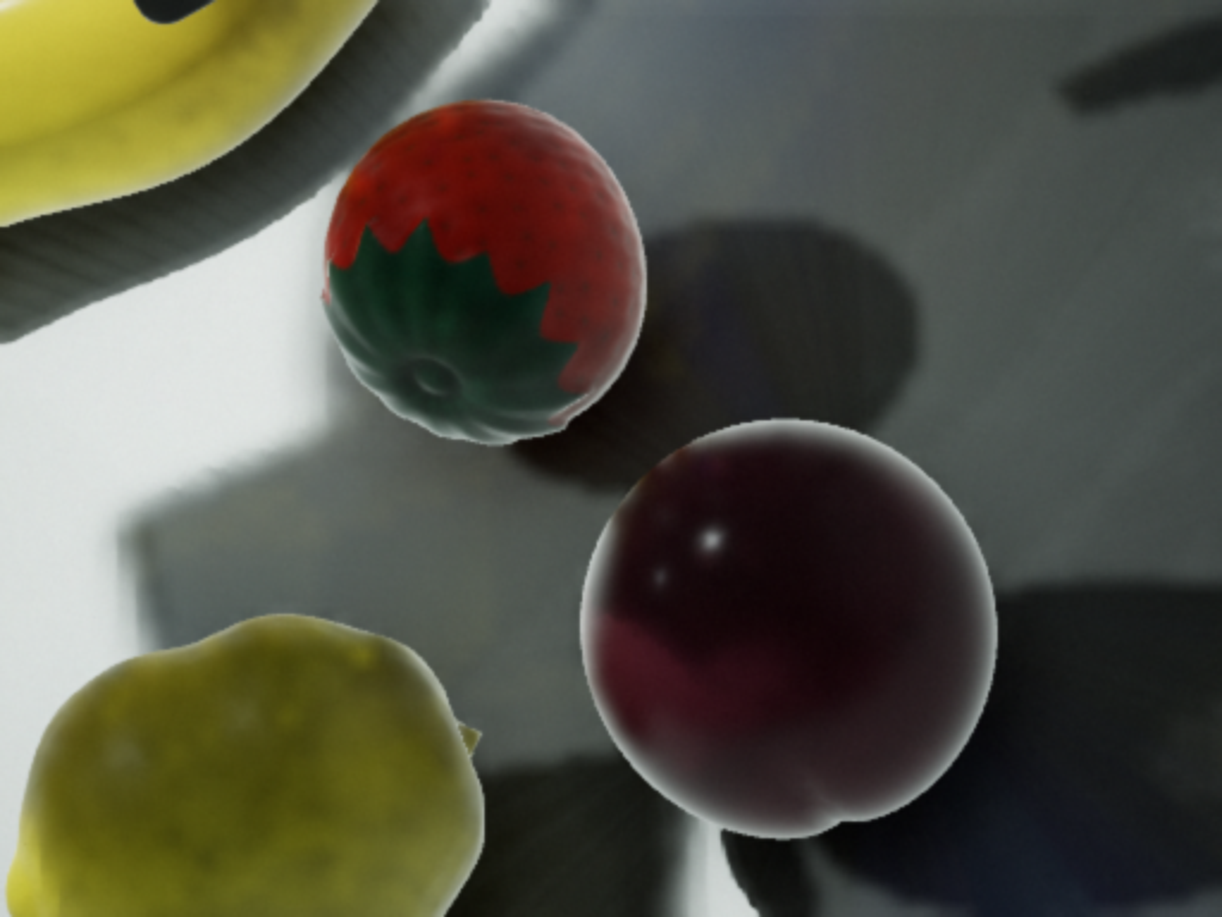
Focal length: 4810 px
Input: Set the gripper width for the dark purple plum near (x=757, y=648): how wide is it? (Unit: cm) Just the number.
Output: 5.0
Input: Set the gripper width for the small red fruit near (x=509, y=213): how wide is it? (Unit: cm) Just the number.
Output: 4.6
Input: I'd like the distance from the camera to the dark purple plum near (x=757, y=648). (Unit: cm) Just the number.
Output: 56.8
